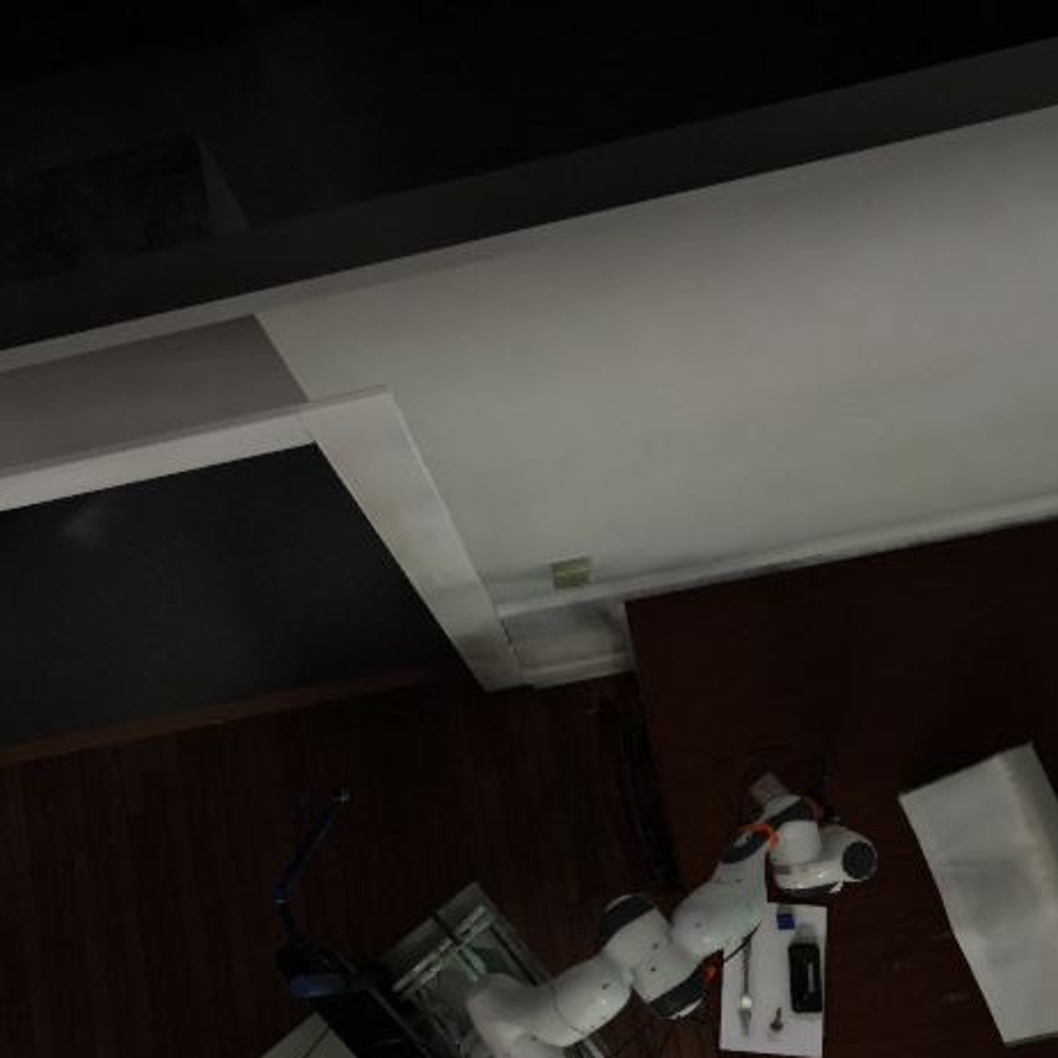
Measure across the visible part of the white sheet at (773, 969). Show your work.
Real size ≈ 30.1 cm
Edges: (770, 1053), (777, 902)
Apparent size = √((777 − 770)² + (1053 − 902)²) = 151 px
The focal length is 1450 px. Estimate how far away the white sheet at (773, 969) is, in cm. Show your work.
Depth = focal length × real size ÷ apparent size = 1450 × 30.1 ÷ 151 = 289.0 cm
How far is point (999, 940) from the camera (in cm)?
278.3
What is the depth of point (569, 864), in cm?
379.1
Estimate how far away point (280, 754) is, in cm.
395.6
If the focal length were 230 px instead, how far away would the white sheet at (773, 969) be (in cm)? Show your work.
Depth = focal length × real size ÷ apparent size = 230 × 30.1 ÷ 151 = 45.8 cm
